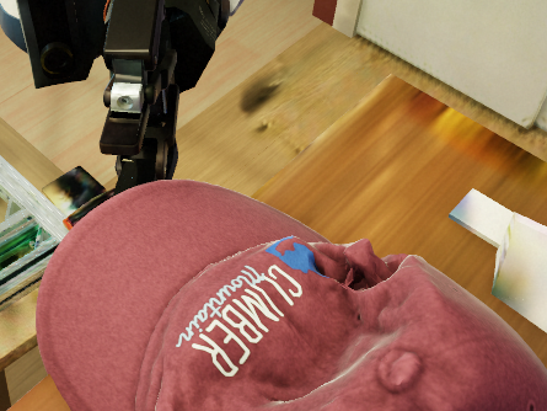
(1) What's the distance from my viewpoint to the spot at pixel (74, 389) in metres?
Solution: It's about 0.415 m away.
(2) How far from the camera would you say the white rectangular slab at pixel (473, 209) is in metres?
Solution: Its depth is about 0.524 m.
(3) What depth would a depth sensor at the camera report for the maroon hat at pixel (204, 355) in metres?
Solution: Roughly 0.384 m.
